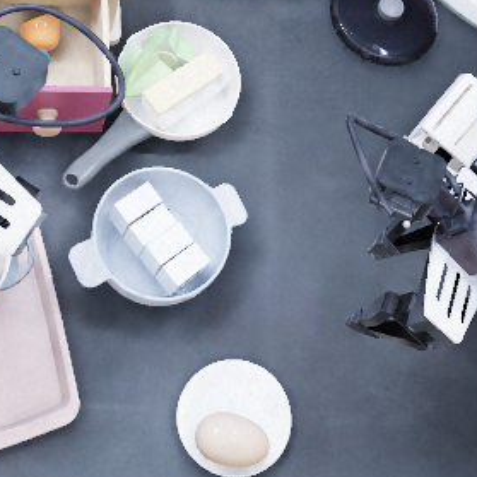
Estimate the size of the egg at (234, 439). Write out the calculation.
True span ≈ 6.1 cm
Edge pixels: (194, 439), (268, 439)
Span in the image = 268 - 194 = 74 px
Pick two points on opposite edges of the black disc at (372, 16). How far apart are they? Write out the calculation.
True span ≈ 11.2 cm
Edge pixels: (330, 16), (437, 16)
Span in the image = 437 - 330 = 107 px
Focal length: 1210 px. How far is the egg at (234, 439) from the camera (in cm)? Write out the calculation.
Distance from the camera = focal length * true span / span in the image = 1210 * 6.1 / 74 = 99.7 cm
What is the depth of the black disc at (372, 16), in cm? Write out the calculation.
Distance from the camera = focal length * true span / span in the image = 1210 * 11.2 / 107 = 126.7 cm
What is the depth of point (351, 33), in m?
1.199
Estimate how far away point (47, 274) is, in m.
1.031
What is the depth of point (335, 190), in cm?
114.2
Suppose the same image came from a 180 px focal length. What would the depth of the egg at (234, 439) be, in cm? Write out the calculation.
Distance from the camera = focal length * true span / span in the image = 180 * 6.1 / 74 = 14.8 cm
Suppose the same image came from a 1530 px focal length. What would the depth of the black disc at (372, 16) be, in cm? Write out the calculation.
Distance from the camera = focal length * true span / span in the image = 1530 * 11.2 / 107 = 160.1 cm
